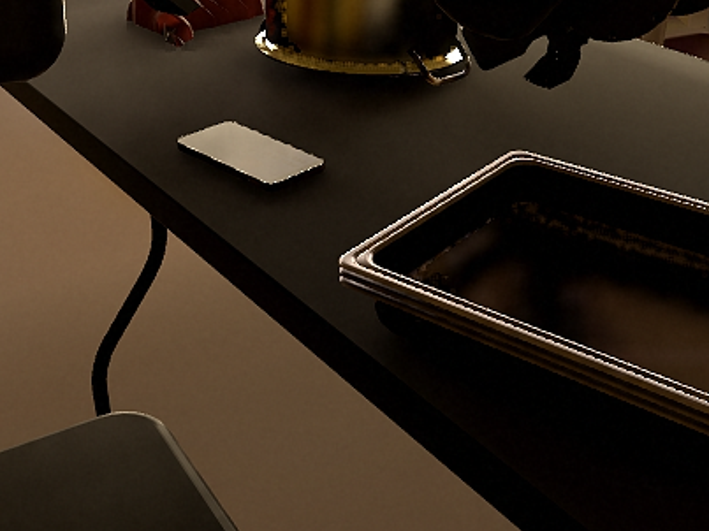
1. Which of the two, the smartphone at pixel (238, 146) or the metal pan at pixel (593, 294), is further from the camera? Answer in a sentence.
The smartphone is further.
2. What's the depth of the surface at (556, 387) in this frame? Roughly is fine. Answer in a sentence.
Its depth is about 0.74m.
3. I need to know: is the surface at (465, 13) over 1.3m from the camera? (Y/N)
N
